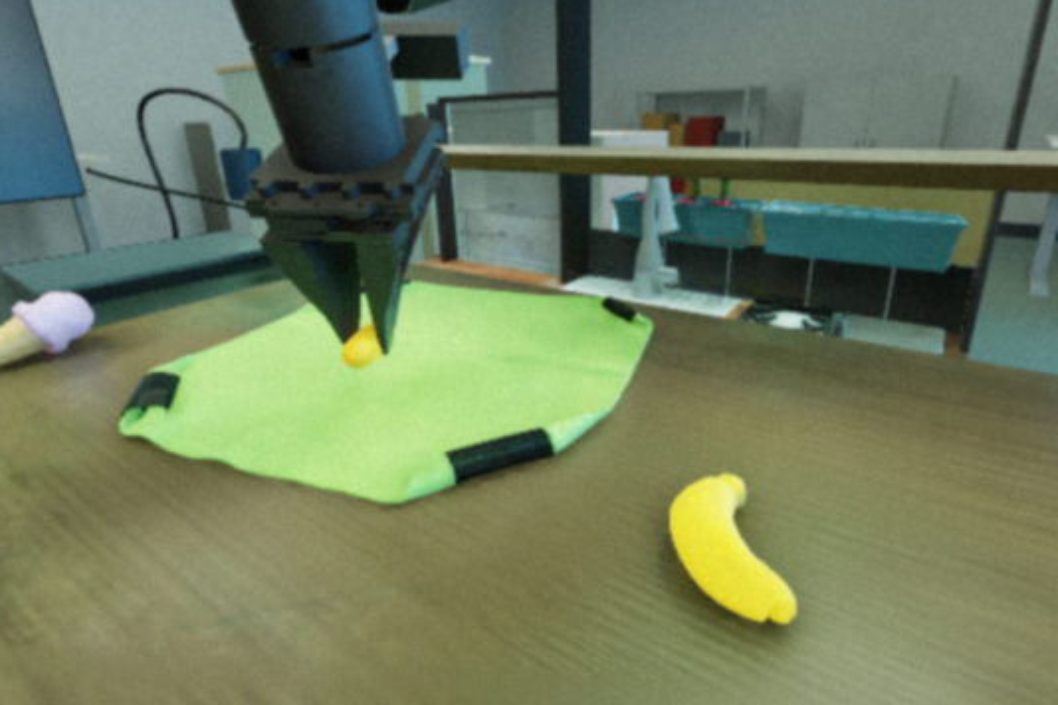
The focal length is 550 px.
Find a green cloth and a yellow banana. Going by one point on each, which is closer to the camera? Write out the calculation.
Green cloth: pixel (369, 428), depth ~ 28.8 cm
Yellow banana: pixel (753, 599), depth ~ 16.8 cm
Depths: 16.8 < 28.8
Closer to the camera: yellow banana
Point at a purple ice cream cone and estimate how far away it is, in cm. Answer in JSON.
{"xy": [34, 327], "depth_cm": 37.6}
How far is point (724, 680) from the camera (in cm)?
15.8
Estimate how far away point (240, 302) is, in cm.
50.5
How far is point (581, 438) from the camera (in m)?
0.28
